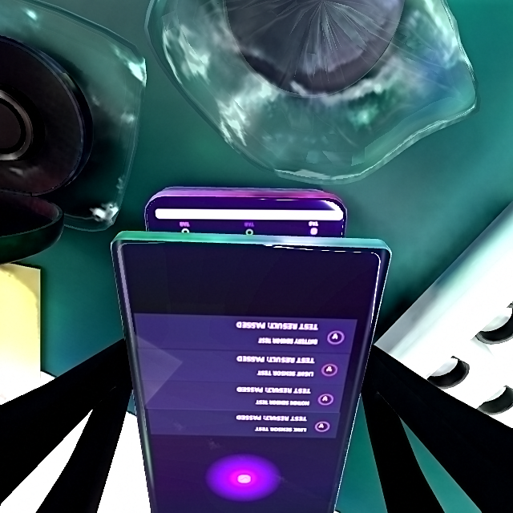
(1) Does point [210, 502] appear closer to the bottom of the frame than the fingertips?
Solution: yes
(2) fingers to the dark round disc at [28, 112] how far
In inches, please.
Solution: 4.4
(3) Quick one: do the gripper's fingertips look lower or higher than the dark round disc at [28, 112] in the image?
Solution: lower
